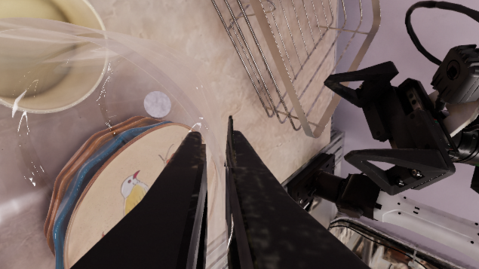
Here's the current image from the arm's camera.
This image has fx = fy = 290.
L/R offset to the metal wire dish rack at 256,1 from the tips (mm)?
right: 42
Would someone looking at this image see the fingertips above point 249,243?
yes
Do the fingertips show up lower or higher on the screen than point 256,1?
lower
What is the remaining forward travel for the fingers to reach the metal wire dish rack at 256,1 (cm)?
25.1
